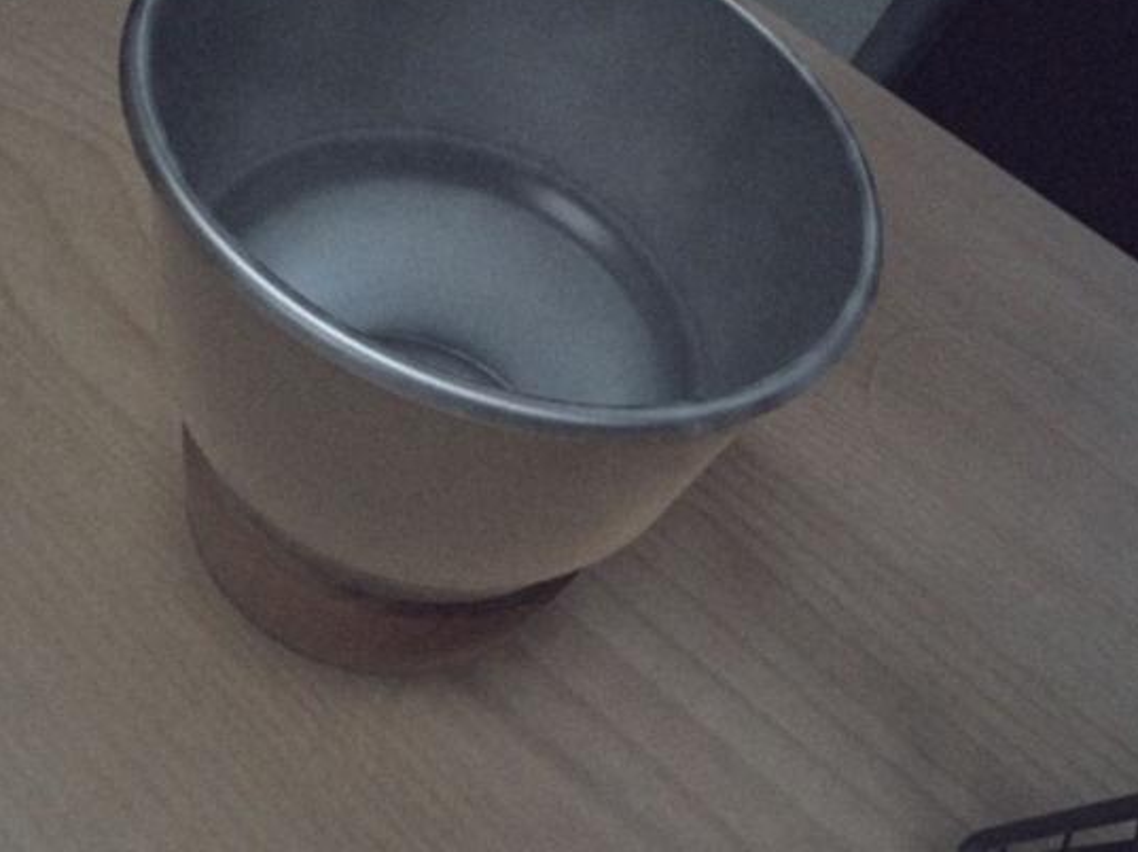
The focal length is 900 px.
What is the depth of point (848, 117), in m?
0.262
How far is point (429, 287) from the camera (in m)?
0.161
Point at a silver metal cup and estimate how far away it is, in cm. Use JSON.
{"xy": [460, 291], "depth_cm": 16.1}
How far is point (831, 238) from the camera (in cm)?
10.0
